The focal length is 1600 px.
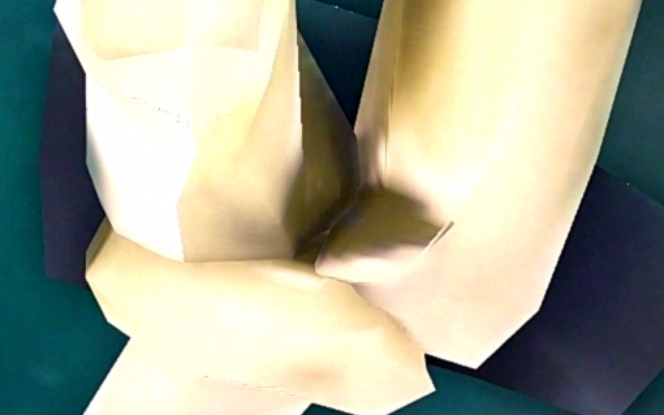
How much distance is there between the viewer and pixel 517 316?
0.544 feet

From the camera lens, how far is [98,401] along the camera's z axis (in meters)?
0.178

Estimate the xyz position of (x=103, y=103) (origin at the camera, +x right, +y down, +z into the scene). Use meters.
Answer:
(-0.021, -0.009, 0.143)

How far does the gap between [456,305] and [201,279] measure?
2.6 centimetres

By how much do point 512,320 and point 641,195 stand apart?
3.3cm

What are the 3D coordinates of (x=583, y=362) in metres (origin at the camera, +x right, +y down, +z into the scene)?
(0.030, 0.019, 0.194)

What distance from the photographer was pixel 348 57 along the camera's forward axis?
0.187 metres

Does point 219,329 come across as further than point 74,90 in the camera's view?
No

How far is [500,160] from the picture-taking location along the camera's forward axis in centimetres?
15.1

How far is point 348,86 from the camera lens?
0.188m

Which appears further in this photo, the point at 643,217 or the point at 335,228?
the point at 643,217

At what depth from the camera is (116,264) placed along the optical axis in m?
0.169

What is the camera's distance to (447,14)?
15.0cm

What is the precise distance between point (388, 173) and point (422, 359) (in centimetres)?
2.3

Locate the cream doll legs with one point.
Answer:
(458, 154)

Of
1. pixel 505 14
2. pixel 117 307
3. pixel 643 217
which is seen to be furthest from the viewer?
pixel 643 217

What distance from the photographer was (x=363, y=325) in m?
0.160

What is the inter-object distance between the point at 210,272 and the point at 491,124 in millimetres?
33
